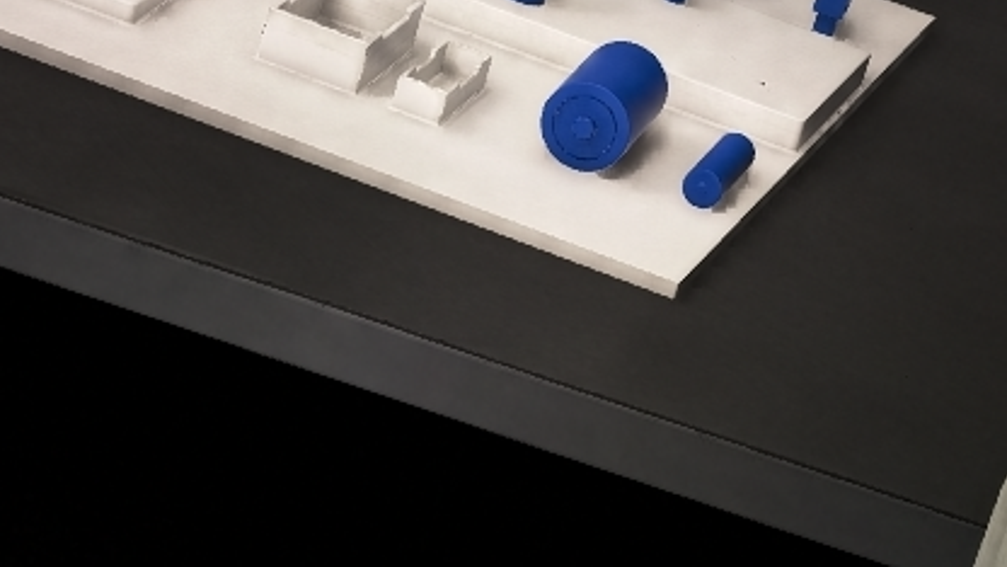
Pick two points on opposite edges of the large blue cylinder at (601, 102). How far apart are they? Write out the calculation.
True span ≈ 3.3 cm
Edges: (571, 73), (636, 137)
Span in the image = √((636 − 571)² + (137 − 73)²) = 91 px
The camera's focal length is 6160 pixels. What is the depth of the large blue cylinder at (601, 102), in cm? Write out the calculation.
Distance from the camera = focal length × true span ÷ span in the image = 6160 × 3.3 ÷ 91 = 223.4 cm
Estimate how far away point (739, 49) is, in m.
2.306
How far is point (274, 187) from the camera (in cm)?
209.7
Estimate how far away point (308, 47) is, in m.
2.186
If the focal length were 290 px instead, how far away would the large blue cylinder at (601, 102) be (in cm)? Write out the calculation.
Distance from the camera = focal length × true span ÷ span in the image = 290 × 3.3 ÷ 91 = 10.5 cm
